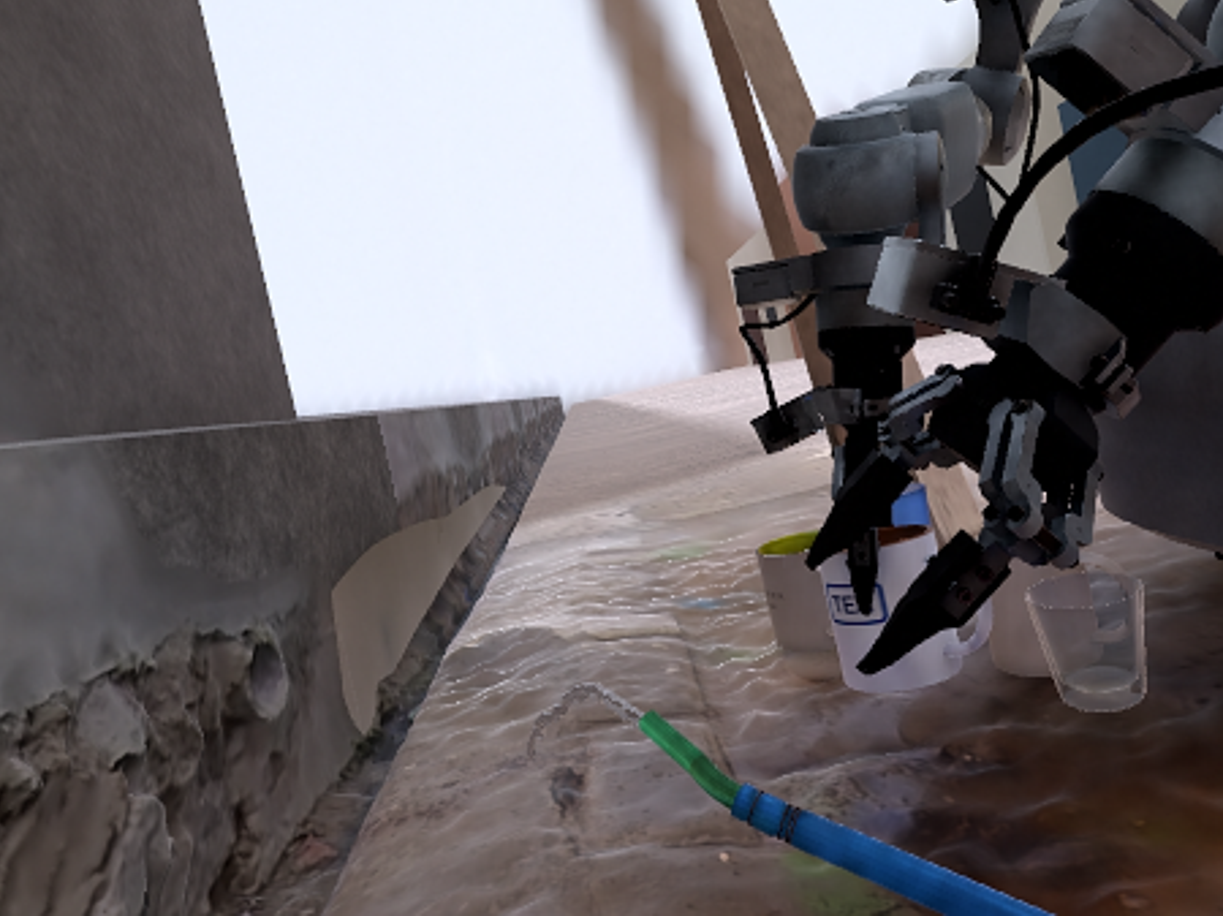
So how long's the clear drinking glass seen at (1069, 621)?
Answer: ~9.9 cm
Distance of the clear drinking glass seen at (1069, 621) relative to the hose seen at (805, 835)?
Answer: ~26.2 cm
